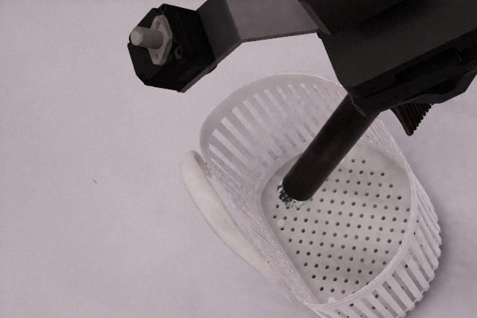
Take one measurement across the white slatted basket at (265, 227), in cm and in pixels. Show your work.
Actual size ≈ 15.9 cm
Opposite edges: (216, 105), (425, 291)
Size in pixels = √((425 - 216)² + (291 - 105)²) = 280 px
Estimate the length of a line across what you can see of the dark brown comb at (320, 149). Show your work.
Actual size ≈ 1.8 cm
Opposite edges: (311, 142), (338, 163)
Size in pixels = √((338 - 311)² + (163 - 142)²) = 34 px
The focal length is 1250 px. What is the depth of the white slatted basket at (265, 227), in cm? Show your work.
Distance = focal length · actual size / size in pixels = 1250 · 15.9 / 280 = 71.0 cm
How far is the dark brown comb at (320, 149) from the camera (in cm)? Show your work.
Distance = focal length · actual size / size in pixels = 1250 · 1.8 / 34 = 66.2 cm
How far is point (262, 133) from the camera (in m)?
0.732
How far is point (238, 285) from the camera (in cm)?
75.5
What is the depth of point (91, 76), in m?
0.837
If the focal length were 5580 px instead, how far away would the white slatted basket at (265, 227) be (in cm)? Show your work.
Distance = focal length · actual size / size in pixels = 5580 · 15.9 / 280 = 316.9 cm
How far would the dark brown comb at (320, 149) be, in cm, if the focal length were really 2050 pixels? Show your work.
Distance = focal length · actual size / size in pixels = 2050 · 1.8 / 34 = 108.5 cm
